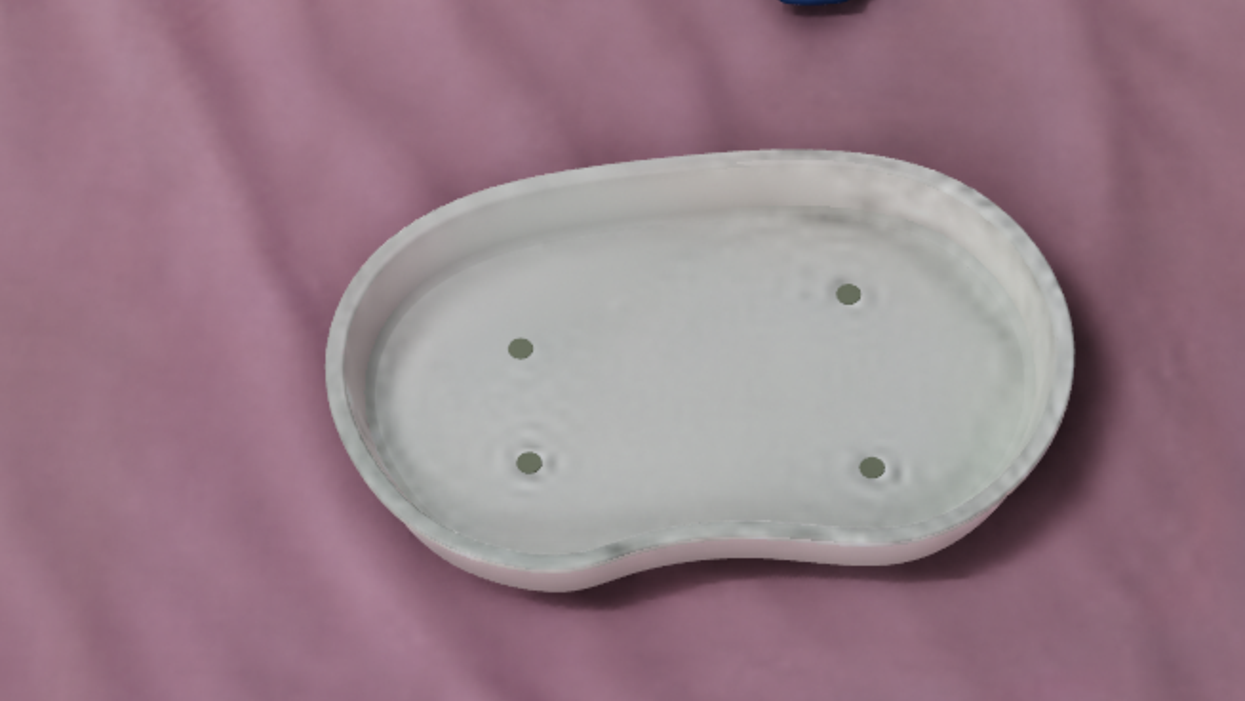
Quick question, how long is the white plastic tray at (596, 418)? roughly 170 millimetres
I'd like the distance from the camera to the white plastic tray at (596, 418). roughly 1184 millimetres
